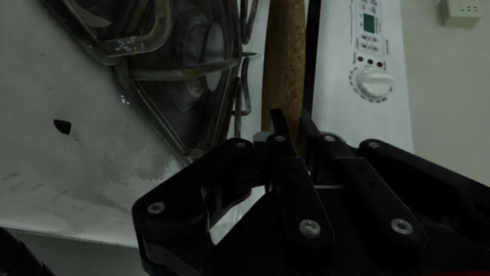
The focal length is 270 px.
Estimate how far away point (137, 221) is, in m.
0.079
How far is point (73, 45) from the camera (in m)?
0.112
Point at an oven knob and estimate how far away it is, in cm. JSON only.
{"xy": [369, 84], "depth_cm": 41.2}
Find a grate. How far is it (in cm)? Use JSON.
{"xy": [196, 71], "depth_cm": 14.9}
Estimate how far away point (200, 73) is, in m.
0.155
